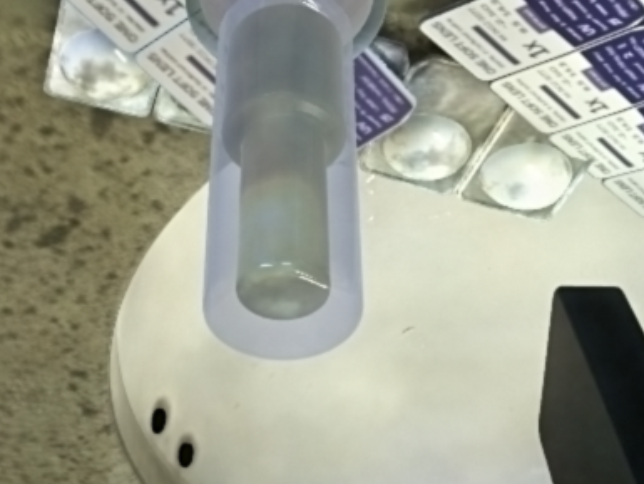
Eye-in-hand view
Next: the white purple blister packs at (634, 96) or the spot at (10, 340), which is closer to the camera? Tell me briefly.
the white purple blister packs at (634, 96)
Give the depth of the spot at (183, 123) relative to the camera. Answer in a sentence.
The spot at (183, 123) sits about 11.0 inches away.
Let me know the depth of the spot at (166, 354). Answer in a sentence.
The spot at (166, 354) sits about 18.5 inches away.
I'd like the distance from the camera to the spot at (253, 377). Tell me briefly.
Somewhere near 20.9 inches.
